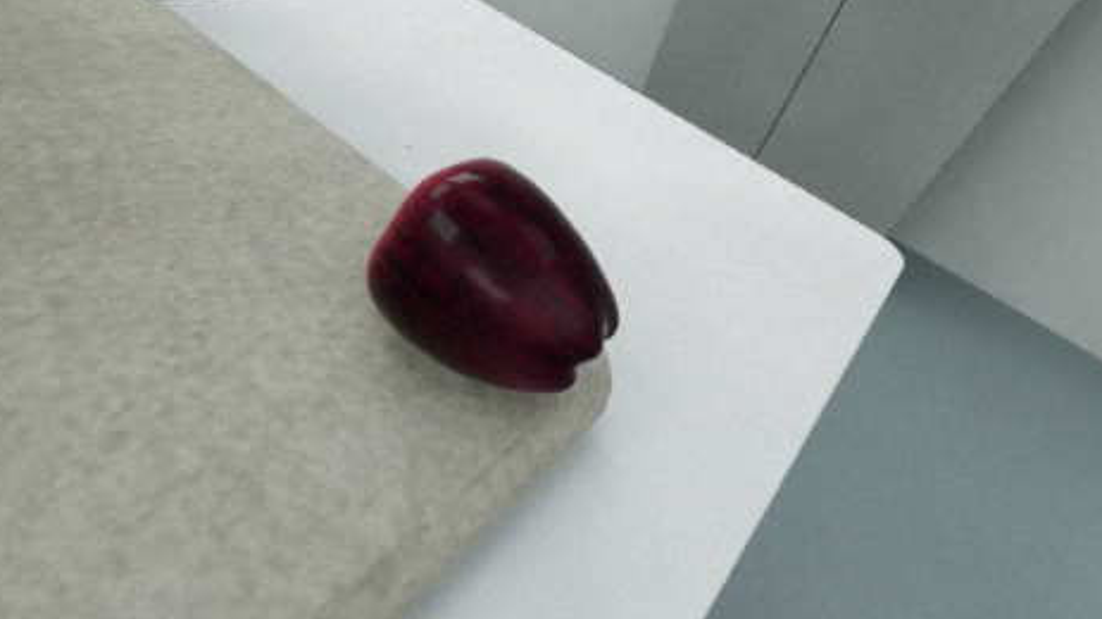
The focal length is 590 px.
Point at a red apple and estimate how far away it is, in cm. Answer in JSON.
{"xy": [460, 282], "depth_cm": 16.4}
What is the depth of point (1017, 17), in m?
1.347
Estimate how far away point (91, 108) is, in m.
0.250
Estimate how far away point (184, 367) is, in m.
0.176
